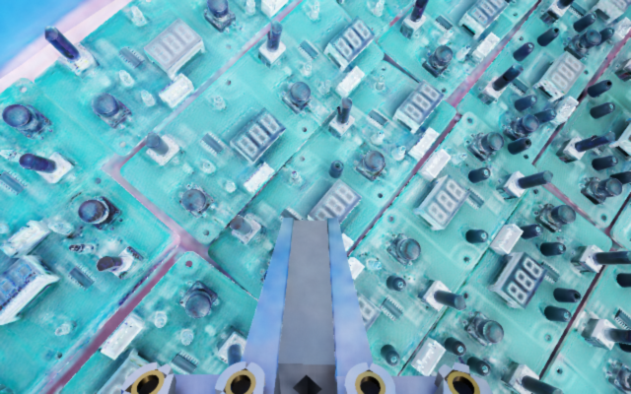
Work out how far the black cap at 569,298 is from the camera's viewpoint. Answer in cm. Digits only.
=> 14.8
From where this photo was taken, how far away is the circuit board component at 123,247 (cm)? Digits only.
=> 13.7
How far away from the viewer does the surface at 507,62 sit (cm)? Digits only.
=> 18.2
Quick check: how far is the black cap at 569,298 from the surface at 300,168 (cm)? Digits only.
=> 14.1
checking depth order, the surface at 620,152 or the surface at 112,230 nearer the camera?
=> surface at 112,230
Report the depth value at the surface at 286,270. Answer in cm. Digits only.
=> 9.9
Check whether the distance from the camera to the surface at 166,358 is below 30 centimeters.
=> yes
